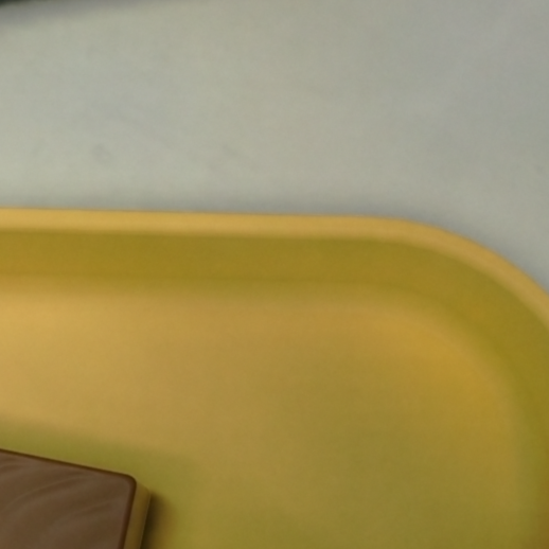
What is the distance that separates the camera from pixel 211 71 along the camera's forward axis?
14.1 cm

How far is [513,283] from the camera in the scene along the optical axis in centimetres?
11.6

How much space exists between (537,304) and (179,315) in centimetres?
5.4

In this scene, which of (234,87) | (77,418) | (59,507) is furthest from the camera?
(234,87)

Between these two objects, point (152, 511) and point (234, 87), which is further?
point (234, 87)

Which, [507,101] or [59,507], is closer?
[59,507]

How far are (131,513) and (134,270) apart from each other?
0.039 m

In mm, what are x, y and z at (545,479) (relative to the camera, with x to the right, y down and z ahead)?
(41, 31, 118)

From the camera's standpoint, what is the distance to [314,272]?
12.3 centimetres

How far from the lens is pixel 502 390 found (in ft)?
0.406

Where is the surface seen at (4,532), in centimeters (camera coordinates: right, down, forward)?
(-3.5, 3.3, 9.8)

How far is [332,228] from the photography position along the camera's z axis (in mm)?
117

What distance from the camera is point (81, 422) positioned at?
11.9 cm

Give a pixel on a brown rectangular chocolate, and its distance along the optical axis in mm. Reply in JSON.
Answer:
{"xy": [92, 530], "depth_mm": 99}

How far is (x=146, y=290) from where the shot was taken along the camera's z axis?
12.5 cm

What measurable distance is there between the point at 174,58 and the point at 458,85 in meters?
0.051

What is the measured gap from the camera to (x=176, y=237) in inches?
4.59
